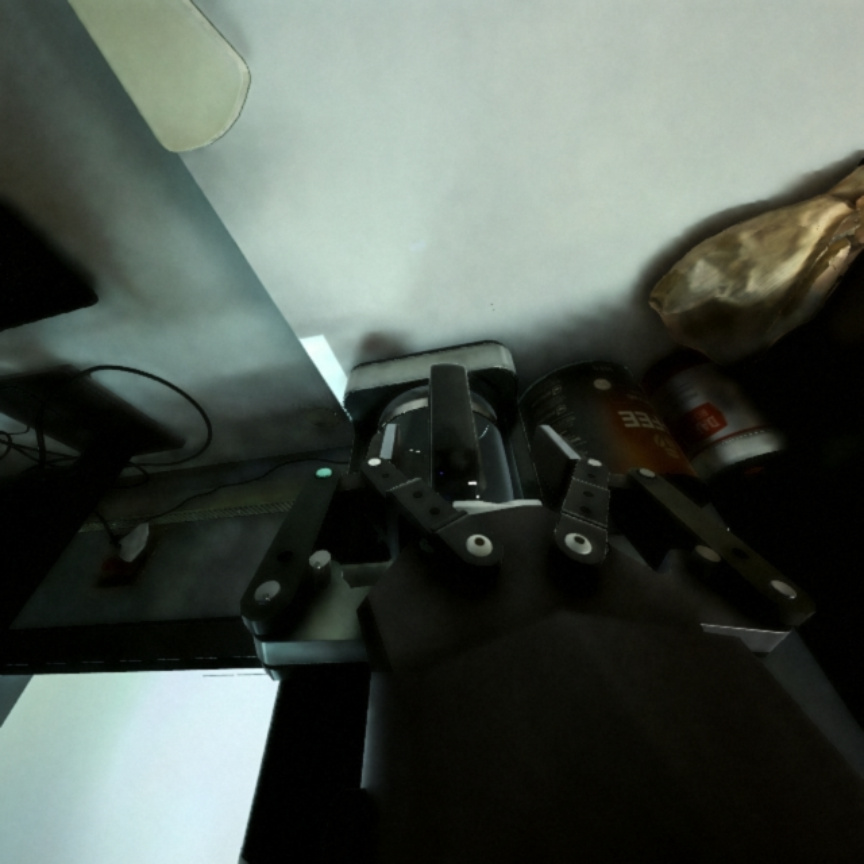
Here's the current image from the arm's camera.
<question>How much does the wrist need to advance for the fingertips to be even with the crumpled tan bag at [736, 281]?
A. 4 centimeters B. 9 centimeters C. 45 centimeters D. 21 centimeters</question>
<answer>B</answer>
<question>What lateral offset separates the crumpled tan bag from the gripper's fingertips?
A. right: 22 centimeters B. left: 22 centimeters</question>
<answer>A</answer>
<question>How far do I shift left or right to line up with the point at [839, 546]?
A. right: 36 centimeters B. left: 36 centimeters</question>
<answer>A</answer>
<question>On the wrist camera, does the arm need to shift up or down to be pointed dead at the crumpled tan bag?
A. down B. up</question>
<answer>B</answer>
<question>What is the distance that the fingertips are from the point at [301, 265]?
A. 14 centimeters B. 56 centimeters C. 35 centimeters D. 22 centimeters</question>
<answer>D</answer>
<question>Are my finger tips less than 11 centimeters off from the point at [285, 99]?
A. No B. Yes</question>
<answer>A</answer>
